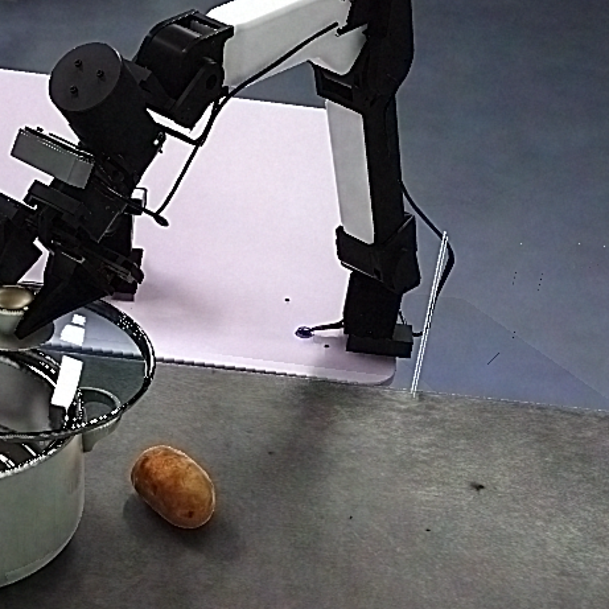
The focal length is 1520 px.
(1) Would you say the orange brown potato at (182, 496) is wider than 0.1 m?
Solution: Nope.
(2) What's the distance to the orange brown potato at (182, 496) from the camera position (metres)? Roughly is fine. Number only.
Solution: 1.4
(3) What depth would a depth sensor at the camera report for the clear glass lid at (105, 357) (metres)? Roughly is fine. Number only.
Solution: 1.2
